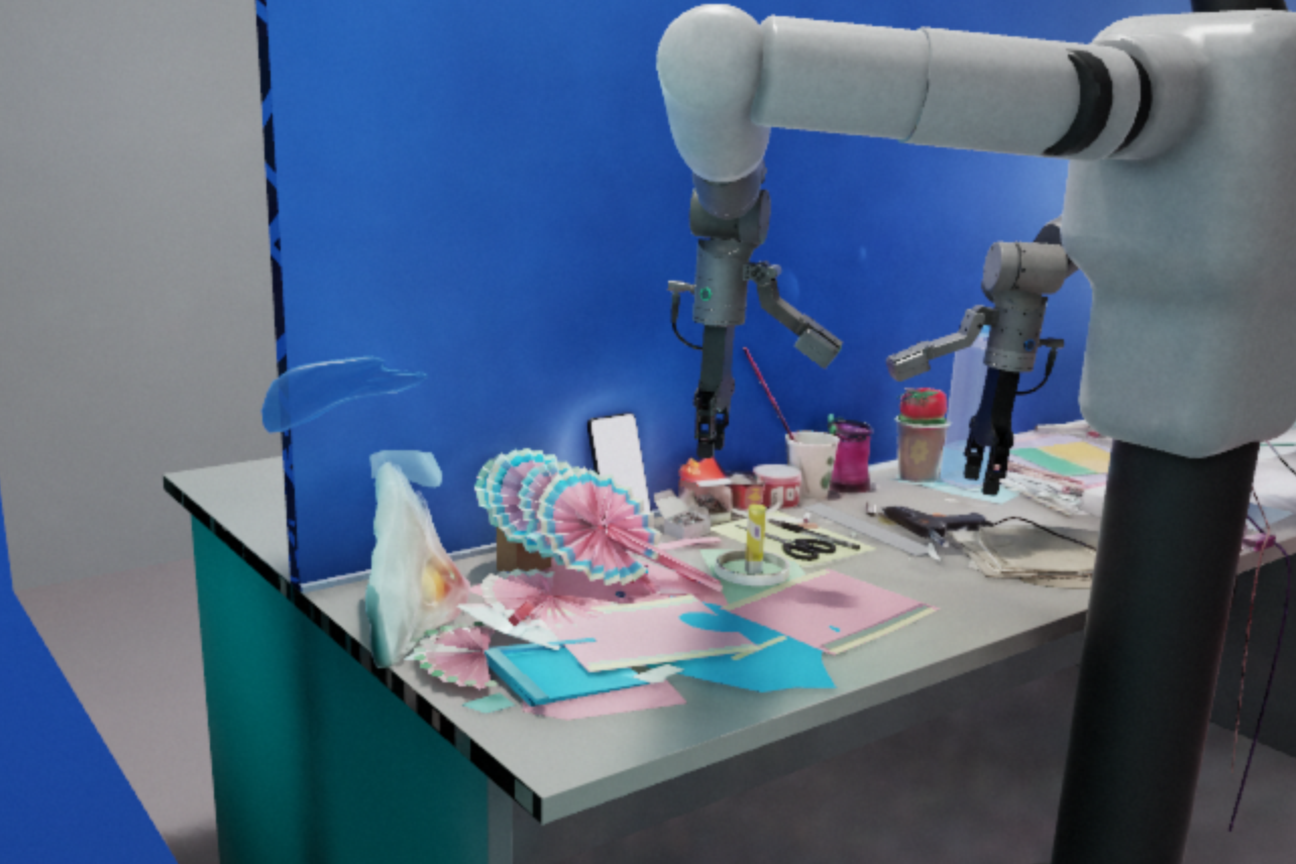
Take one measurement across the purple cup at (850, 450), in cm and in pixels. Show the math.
Real span ≈ 10.8 cm
Opposite edges: (850, 420), (850, 492)
Span in the image = 492 - 420 = 72 px
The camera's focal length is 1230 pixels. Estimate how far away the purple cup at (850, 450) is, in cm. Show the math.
Depth = focal length × real span / span in the image = 1230 × 10.8 / 72 = 184.5 cm
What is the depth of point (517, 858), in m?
1.657
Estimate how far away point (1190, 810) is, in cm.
128.0
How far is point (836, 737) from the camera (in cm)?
197.6
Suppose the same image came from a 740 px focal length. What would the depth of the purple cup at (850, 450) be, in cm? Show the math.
Depth = focal length × real span / span in the image = 740 × 10.8 / 72 = 111.0 cm
